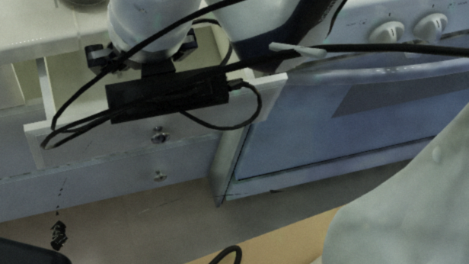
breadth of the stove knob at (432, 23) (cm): 3.8
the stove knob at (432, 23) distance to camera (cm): 96.5
